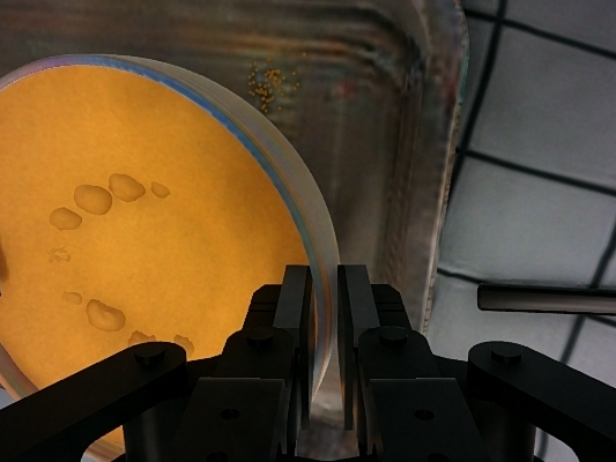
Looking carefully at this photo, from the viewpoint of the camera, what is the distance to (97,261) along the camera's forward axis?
0.188 meters

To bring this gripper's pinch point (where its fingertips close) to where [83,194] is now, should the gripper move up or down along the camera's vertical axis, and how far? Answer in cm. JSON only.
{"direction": "up", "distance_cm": 2.9}

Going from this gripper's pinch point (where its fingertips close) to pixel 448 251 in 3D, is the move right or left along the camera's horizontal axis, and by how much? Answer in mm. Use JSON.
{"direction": "right", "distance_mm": 40}

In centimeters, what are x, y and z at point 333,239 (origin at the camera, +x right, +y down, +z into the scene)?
(0.6, 0.2, 15.6)

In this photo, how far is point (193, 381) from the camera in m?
0.110

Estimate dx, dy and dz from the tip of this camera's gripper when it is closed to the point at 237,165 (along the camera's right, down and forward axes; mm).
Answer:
(-20, -35, -3)

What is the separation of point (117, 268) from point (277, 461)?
0.379ft

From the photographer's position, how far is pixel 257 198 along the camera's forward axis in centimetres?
15.1

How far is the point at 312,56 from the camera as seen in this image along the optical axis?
20.0cm

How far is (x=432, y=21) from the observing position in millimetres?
170

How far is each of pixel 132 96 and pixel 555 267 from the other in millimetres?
129

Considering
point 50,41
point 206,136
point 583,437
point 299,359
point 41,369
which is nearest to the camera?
point 583,437

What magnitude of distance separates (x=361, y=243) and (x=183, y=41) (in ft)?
0.292

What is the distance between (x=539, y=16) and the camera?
0.176m

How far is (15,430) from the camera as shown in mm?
89

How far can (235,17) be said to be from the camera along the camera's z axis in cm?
20.6

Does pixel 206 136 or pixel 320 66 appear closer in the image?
pixel 206 136

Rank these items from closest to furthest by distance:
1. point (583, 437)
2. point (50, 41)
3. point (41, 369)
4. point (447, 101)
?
point (583, 437), point (447, 101), point (41, 369), point (50, 41)

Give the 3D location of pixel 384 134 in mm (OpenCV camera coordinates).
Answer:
(23, -30, 199)

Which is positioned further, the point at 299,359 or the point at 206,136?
the point at 206,136

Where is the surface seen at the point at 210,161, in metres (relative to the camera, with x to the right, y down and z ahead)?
(-0.023, -0.017, 0.153)

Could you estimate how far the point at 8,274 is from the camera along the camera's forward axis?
0.188 meters

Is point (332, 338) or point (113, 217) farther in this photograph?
point (113, 217)

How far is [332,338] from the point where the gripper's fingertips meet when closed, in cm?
0.6

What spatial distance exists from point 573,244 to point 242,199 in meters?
0.100

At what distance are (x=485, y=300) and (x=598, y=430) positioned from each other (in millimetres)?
112

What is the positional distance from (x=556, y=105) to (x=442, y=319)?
7.5 cm
